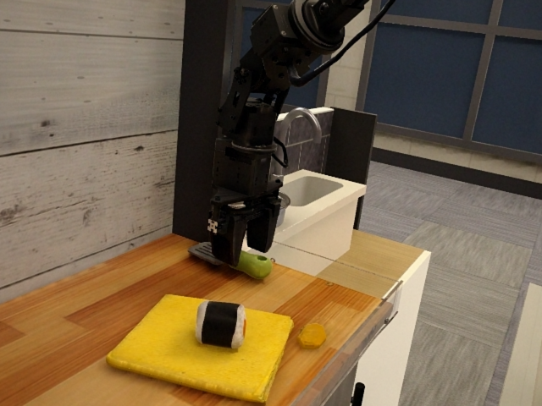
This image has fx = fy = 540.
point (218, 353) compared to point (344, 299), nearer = point (218, 353)
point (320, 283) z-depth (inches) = 20.6
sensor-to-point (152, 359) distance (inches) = 14.5
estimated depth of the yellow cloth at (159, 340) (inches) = 15.4
